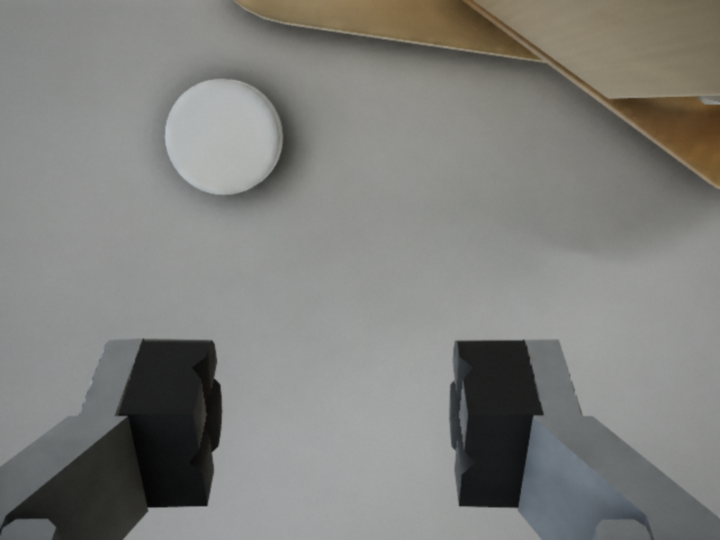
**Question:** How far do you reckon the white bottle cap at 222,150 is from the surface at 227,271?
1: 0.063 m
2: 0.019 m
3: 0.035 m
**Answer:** 3

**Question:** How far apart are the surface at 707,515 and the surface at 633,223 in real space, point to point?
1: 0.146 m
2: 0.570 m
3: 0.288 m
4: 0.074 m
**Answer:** 1

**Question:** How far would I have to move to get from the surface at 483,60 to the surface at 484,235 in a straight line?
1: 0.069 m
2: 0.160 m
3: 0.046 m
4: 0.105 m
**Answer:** 3

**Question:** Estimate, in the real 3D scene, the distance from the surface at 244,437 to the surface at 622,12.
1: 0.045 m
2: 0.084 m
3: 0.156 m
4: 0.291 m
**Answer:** 3

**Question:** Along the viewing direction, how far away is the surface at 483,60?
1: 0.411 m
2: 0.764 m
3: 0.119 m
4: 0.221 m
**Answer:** 4

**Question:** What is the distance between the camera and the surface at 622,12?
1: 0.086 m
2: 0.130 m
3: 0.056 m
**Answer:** 2

